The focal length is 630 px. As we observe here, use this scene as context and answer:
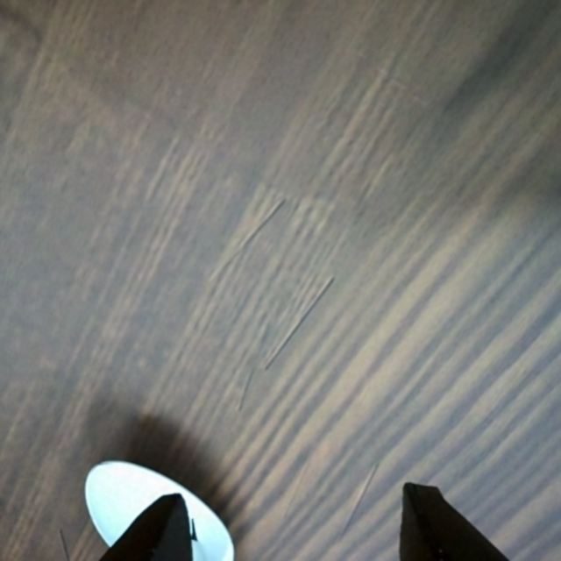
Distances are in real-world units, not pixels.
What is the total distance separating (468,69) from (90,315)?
12.5 centimetres

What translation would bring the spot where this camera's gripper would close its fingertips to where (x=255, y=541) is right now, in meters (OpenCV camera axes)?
(-0.011, 0.052, 0.119)

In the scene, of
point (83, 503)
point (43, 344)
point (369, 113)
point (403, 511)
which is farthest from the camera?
point (83, 503)

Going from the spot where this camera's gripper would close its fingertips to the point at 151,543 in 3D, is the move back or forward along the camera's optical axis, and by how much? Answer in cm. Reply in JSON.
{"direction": "back", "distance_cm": 1.7}

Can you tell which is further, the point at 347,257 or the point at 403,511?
the point at 347,257

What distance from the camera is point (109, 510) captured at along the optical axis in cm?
19.8

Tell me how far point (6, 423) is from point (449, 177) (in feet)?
0.511

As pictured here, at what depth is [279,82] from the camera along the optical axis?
0.528 feet

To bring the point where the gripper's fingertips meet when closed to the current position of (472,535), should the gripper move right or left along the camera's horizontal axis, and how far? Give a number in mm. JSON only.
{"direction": "right", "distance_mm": 21}

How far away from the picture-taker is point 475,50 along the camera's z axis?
6.12 inches

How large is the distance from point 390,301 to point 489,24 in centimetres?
7.6

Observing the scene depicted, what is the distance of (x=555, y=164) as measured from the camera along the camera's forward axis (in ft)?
0.537

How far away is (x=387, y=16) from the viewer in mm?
154

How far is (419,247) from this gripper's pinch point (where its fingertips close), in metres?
0.098

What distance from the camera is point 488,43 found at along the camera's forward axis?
155mm

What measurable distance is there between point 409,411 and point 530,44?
0.107 metres

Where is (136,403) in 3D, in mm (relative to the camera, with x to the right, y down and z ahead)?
(-45, 39, 197)

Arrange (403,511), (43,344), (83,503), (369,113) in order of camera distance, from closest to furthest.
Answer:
(403,511), (369,113), (43,344), (83,503)

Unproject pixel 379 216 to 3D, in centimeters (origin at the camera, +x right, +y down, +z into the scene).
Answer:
(2.7, -1.7, 17.1)

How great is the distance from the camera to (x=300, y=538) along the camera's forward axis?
0.693 feet

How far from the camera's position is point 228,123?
16.5 centimetres

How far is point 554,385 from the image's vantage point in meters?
0.186

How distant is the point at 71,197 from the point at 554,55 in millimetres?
131

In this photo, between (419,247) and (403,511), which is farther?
(419,247)

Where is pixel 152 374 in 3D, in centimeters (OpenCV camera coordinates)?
(-3.9, 2.9, 19.3)

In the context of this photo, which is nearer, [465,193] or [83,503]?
[465,193]

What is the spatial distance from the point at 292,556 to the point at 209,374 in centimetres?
7.4
